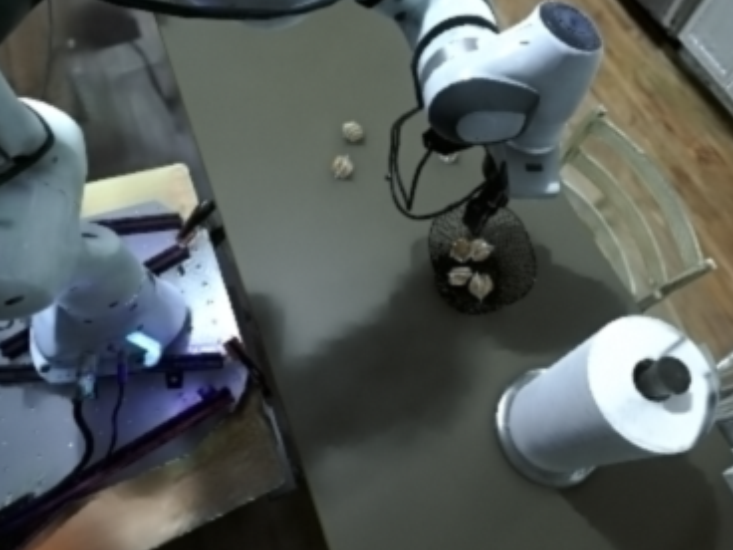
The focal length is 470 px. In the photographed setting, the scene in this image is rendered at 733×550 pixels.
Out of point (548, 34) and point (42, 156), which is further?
point (42, 156)

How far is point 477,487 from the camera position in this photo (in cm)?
67.4

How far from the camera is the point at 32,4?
0.301 metres

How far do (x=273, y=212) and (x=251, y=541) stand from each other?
109.0 cm

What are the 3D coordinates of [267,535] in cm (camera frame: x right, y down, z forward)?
(-26.7, 77.4, 148.0)

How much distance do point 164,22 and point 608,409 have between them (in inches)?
44.88

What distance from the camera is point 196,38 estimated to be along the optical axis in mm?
1062

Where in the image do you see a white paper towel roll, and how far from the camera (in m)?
[592, 401], 0.430 m

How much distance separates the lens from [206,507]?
0.780 metres

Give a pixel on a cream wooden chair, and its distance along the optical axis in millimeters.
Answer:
[688,234], 862 millimeters

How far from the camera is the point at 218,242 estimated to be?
1.067 metres

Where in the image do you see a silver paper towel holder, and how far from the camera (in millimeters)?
(508, 445), 683 millimeters

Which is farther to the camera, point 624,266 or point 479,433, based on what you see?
point 624,266

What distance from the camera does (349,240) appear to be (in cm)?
85.2

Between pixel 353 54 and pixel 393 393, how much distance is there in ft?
2.463

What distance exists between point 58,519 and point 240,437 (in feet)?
0.847

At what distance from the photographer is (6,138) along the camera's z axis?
0.456m

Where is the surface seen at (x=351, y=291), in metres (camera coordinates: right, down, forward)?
(-0.013, 0.029, 0.809)

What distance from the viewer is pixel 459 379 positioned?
742 millimetres

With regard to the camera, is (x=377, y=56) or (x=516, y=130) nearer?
(x=516, y=130)
